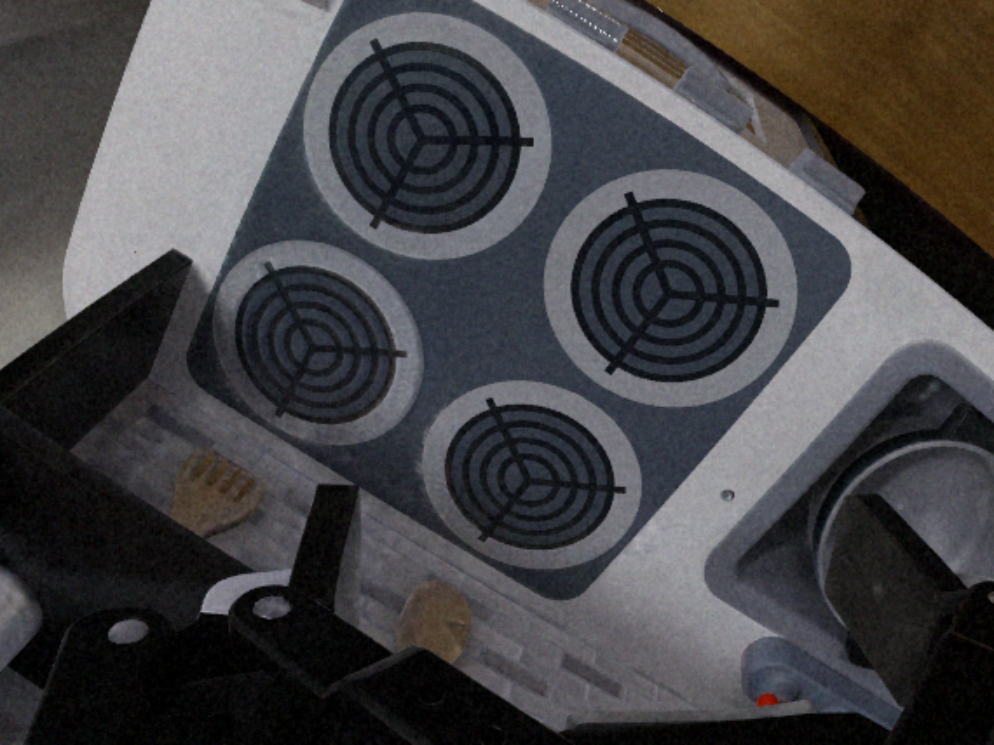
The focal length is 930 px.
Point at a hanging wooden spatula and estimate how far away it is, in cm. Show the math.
Location: (236, 498)
Edge pixels: (177, 474), (247, 518)
Size in pixels = √((247 − 177)² + (518 − 474)²) = 83 px
Actual size ≈ 4.3 cm
Distance from the camera = focal length × actual size / size in pixels = 930 × 4.3 / 83 = 48.2 cm
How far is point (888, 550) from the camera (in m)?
0.141
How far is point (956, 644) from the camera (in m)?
0.098
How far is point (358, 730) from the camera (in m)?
0.090
